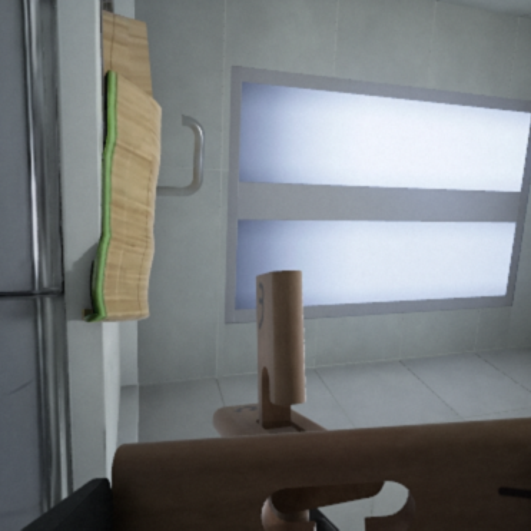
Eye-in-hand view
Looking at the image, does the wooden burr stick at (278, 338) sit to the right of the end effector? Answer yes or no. No.
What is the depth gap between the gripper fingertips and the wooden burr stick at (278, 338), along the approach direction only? 5.3 cm.
